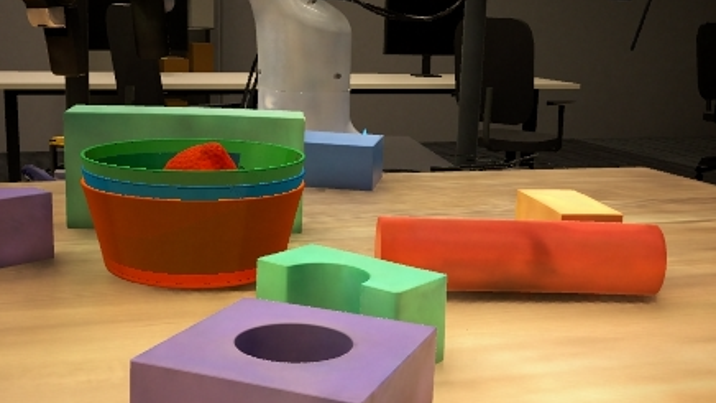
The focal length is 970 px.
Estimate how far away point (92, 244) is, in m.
0.584
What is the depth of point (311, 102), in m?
1.108
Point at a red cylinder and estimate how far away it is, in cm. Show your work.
Location: (483, 244)
Endpoints: (374, 252), (666, 259)
Size in pixels = √((666 - 374)² + (259 - 252)²) = 292 px
Physical size ≈ 15.4 cm
Distance = focal length · physical size / size in pixels = 970 · 15.4 / 292 = 51.2 cm
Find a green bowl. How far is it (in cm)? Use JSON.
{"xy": [265, 165], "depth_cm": 57.0}
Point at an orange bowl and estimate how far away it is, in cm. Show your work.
Location: (252, 227)
Endpoints: (96, 233), (290, 235)
Size in pixels = √((290 - 96)² + (235 - 233)²) = 194 px
Physical size ≈ 10.0 cm
Distance = focal length · physical size / size in pixels = 970 · 10.0 / 194 = 50.0 cm
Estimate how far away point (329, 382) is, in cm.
28.1
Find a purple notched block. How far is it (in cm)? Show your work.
Location: (5, 242)
Endpoints: (2, 187), (2, 268)
Size in pixels = 268 - 187 = 81 px
Physical size ≈ 4.6 cm
Distance = focal length · physical size / size in pixels = 970 · 4.6 / 81 = 55.1 cm
